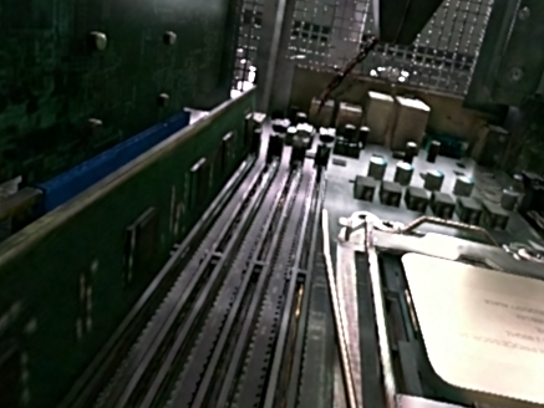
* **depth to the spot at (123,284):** 7.6 centimeters.
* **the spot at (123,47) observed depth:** 11.5 centimeters.
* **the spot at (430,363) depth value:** 7.3 centimeters.
